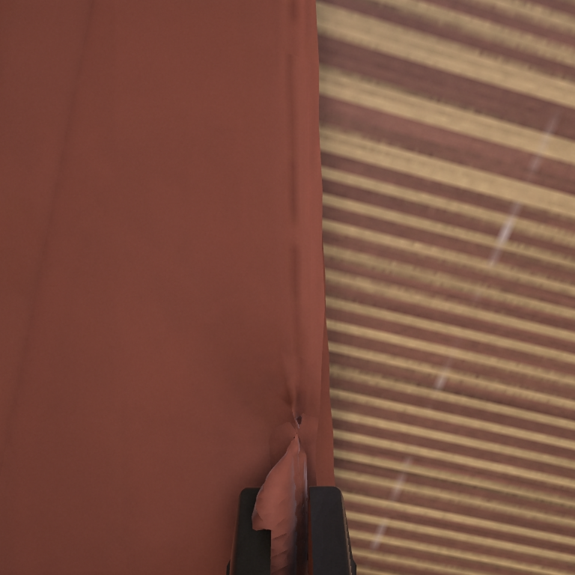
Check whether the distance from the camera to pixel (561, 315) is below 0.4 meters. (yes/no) Yes
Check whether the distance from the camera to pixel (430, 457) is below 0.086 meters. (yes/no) No
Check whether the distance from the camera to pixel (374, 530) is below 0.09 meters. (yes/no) No
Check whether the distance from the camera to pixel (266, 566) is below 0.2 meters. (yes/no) Yes
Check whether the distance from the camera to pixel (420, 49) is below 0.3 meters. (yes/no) Yes
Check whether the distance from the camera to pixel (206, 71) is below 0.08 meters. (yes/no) No
